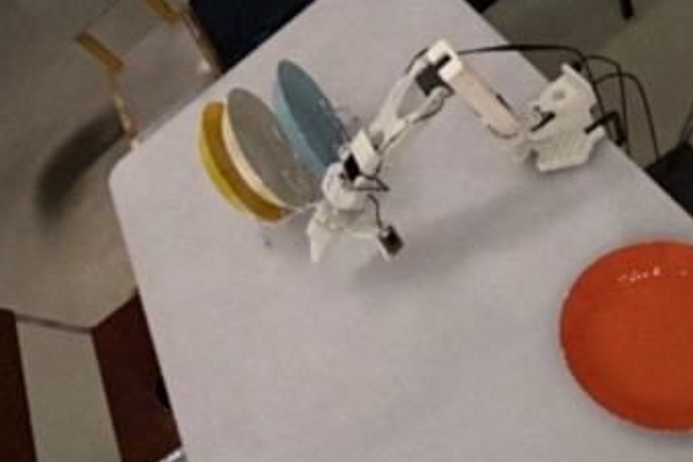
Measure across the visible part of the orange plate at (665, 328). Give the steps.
Real span ≈ 19.8 cm
Edge pixels: (669, 241), (669, 431)
Apparent span = 431 - 241 = 190 px
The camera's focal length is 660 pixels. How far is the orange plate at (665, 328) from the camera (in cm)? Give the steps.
Depth = focal length · real span / apparent span = 660 · 19.8 / 190 = 68.8 cm
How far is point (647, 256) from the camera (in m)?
0.723
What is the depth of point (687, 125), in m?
1.507
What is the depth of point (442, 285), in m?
0.851
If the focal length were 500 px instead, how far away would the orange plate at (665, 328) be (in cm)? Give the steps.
Depth = focal length · real span / apparent span = 500 · 19.8 / 190 = 52.1 cm
